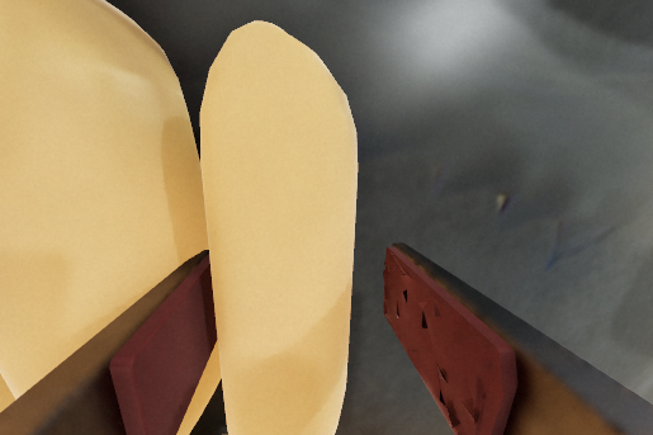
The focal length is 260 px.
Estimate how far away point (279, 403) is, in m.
0.061
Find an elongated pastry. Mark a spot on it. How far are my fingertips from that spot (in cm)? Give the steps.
Where the fingertips would meet: pixel (301, 283), depth ≈ 7.8 cm
Elongated pastry: pixel (280, 142), depth ≈ 4.7 cm
Ahead = object depth - fingertip depth = 4.7 - 7.8 = -3.1 cm
Right of the fingertips ≈ -0.5 cm
Down from the fingertips ≈ -3.2 cm
Straight-line distance = √(ahead² + right² + down²) = √((-3.1)² + (-0.5)² + (-3.2)²) = 4.5 cm
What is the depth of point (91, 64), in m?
0.048
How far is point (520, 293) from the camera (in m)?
0.126
